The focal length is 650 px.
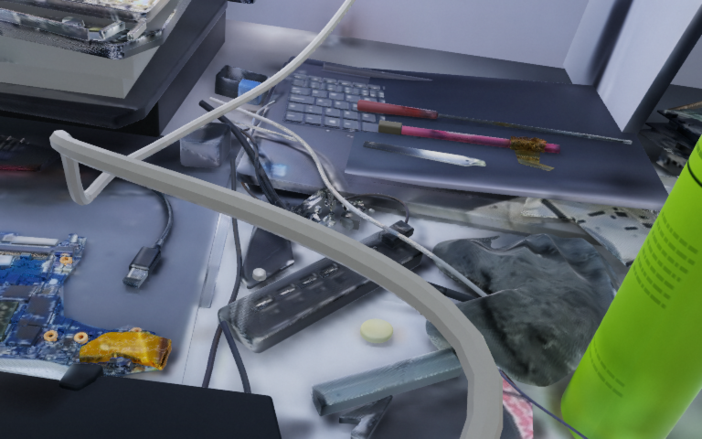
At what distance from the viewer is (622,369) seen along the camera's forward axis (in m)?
0.361

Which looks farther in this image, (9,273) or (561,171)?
(561,171)

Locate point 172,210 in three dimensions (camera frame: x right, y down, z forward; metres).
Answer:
(-0.142, -0.007, 0.518)

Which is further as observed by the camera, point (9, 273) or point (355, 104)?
point (355, 104)

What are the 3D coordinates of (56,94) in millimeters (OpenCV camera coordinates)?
(-243, -103, 538)

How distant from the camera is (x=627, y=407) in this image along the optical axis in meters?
0.367

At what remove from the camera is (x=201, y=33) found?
2.244 ft

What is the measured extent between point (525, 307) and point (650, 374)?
10.3 cm

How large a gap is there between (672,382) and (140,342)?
0.306 m

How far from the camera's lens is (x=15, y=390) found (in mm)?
361

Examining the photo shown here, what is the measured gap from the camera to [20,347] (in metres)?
0.395

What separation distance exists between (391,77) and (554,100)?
0.610 feet

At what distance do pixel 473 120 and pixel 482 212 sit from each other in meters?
0.143

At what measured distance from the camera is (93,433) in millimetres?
347

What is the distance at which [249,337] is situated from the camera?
1.363 feet

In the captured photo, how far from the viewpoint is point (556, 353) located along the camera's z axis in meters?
0.435
